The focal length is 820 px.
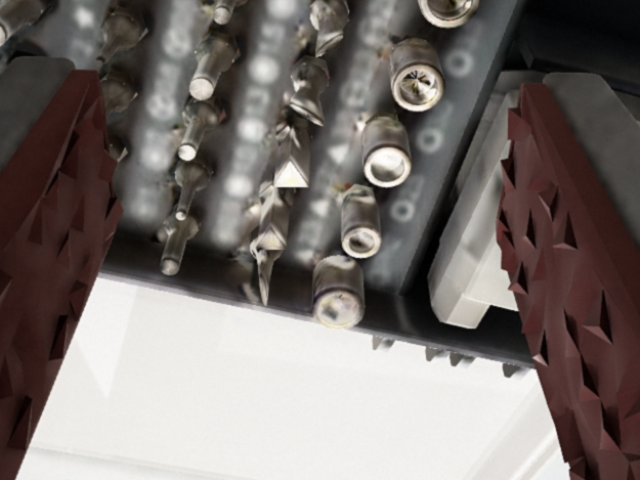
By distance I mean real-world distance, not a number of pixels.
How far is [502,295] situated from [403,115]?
27 millimetres

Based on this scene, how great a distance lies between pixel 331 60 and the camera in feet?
0.324

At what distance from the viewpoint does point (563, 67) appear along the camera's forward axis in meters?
0.091

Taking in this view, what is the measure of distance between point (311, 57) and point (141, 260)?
3.6cm

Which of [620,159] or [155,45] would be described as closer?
[620,159]

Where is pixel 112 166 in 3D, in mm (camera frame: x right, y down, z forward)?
(-19, -7, 74)

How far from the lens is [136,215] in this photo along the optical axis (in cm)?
11.2

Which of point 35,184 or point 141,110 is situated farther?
point 141,110

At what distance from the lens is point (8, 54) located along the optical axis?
9.9 cm

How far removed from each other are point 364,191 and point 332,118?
0.011 meters

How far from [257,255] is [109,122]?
0.026 m

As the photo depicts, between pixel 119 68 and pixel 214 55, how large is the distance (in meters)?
0.014

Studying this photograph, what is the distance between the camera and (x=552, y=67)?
9.1 cm

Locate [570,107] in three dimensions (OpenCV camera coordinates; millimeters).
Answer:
(20, -11, 65)

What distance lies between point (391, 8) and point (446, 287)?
39 millimetres

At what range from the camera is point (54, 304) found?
0.062 m

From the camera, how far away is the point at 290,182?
0.095 m

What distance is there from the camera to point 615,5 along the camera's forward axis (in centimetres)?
10.3

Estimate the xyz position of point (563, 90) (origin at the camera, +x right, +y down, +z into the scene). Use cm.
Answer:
(2.1, -1.3, 6.8)

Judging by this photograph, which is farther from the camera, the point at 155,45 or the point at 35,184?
the point at 155,45

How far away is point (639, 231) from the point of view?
2.00 inches
